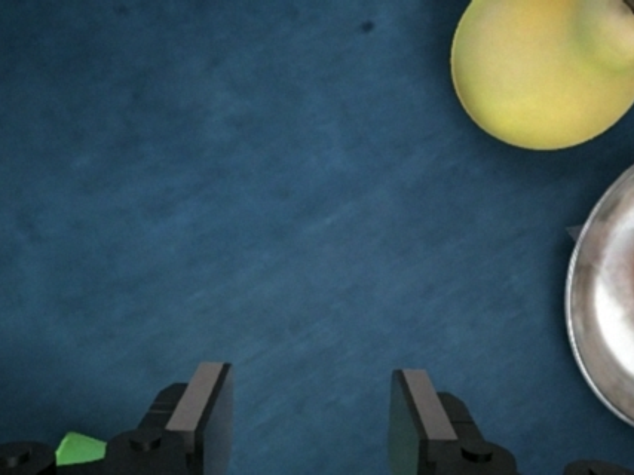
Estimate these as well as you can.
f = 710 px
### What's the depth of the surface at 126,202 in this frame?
11.3 inches

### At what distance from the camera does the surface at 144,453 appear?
4.3 inches

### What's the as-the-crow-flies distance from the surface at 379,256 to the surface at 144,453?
8.1 inches

